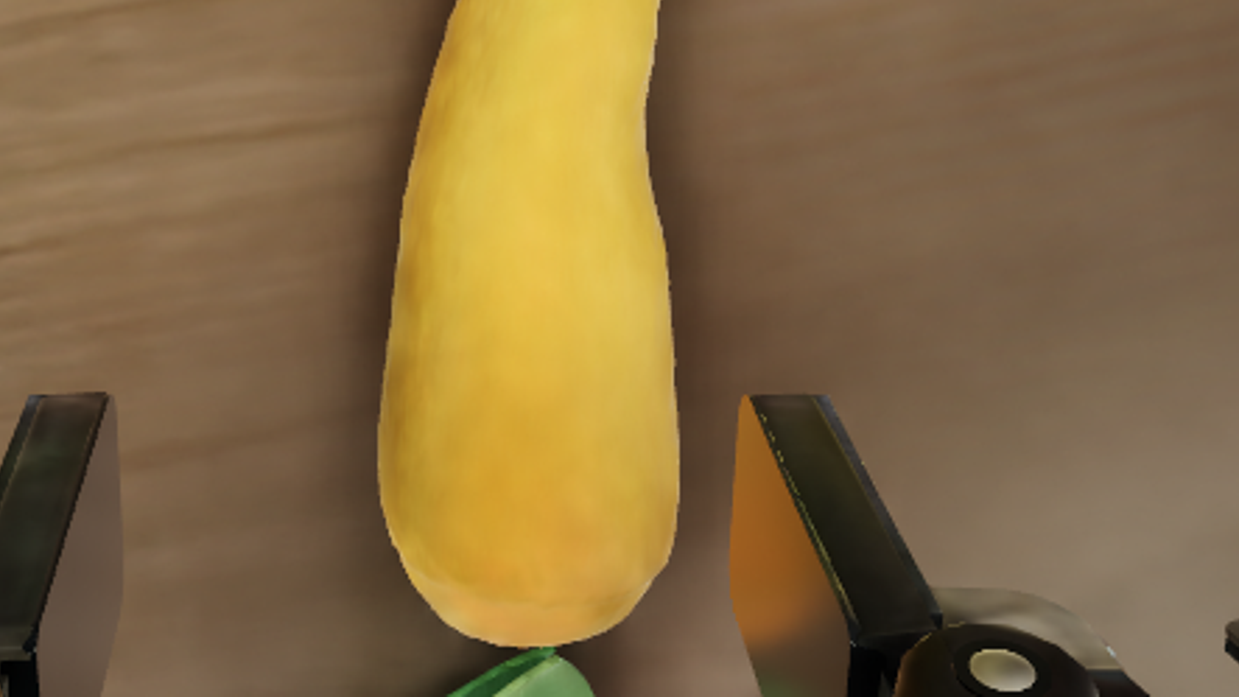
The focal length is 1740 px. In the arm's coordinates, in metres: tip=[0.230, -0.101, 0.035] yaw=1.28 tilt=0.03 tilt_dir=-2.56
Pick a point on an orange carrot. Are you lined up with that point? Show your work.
Orange carrot: at (577, 340)
Going straight down, the gripper lands at: (421, 230)
Offset right in the image: about 0.019 m
Offset up in the image: about -0.011 m
Image right, in the arm's axes = (cos(yaw), sin(yaw)) = (cos(1.28), sin(1.28)) = (0.287, 0.958)
Image up, in the arm's axes = (-sin(yaw), cos(yaw)) = (-0.958, 0.287)
Move = offset right * image right + offset up * image up = 0.019 * (0.287, 0.958) + (-0.011) * (-0.958, 0.287) = (0.016, 0.015) m
Target = tip + move = (0.230, -0.101) + (0.016, 0.015) = (0.246, -0.086) m
Distance to move = sqrt(0.016^2 + 0.015^2) = 0.022 m
Lined up (within 0.02 m)? 0.022 >= 0.02, so no
